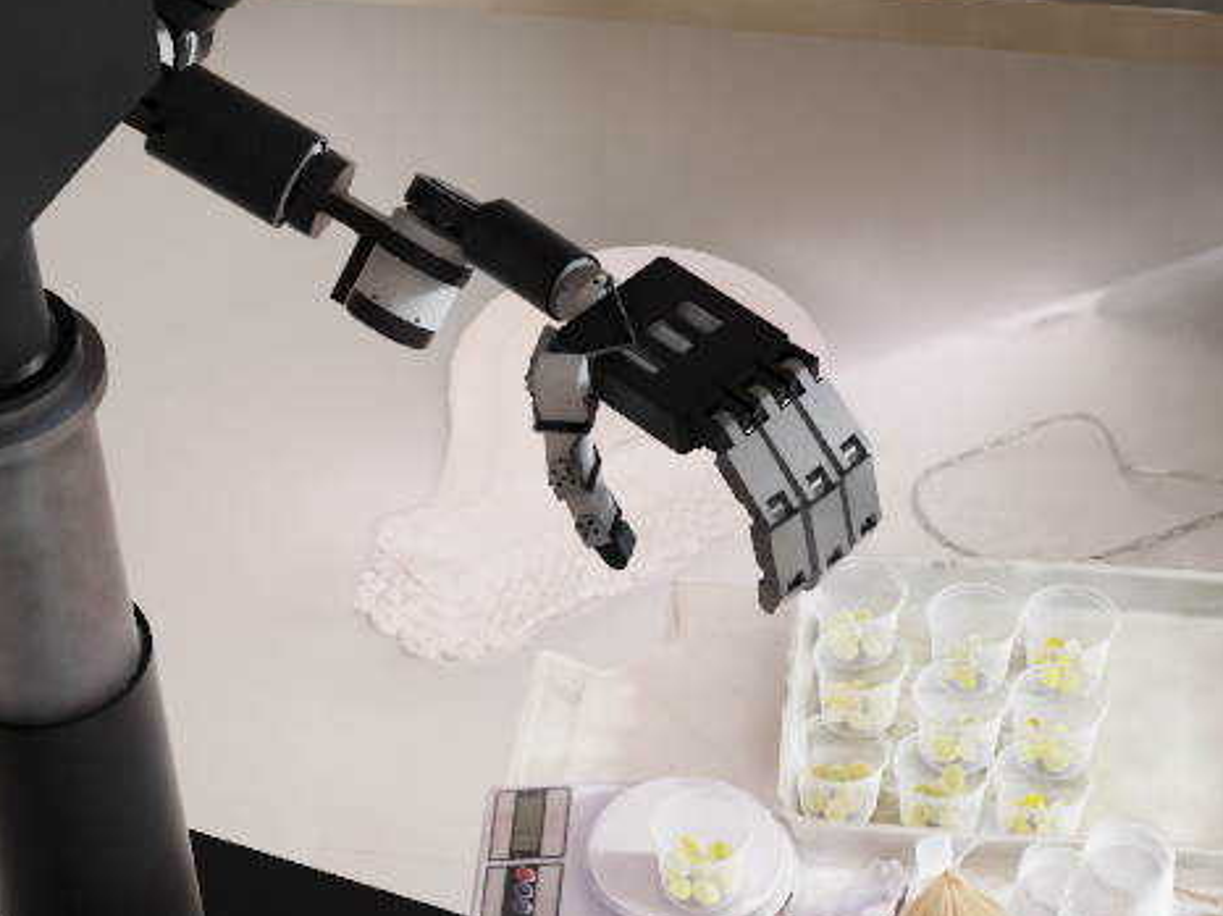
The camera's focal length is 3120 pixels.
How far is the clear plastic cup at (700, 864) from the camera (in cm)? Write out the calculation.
True size ≈ 9.1 cm
Opposite edges: (700, 788), (700, 913)
Apparent size = 913 - 788 = 125 px
Depth = focal length * true size / apparent size = 3120 * 9.1 / 125 = 227.1 cm
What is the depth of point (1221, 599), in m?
2.490
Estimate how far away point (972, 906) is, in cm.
209.4
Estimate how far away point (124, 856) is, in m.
2.318
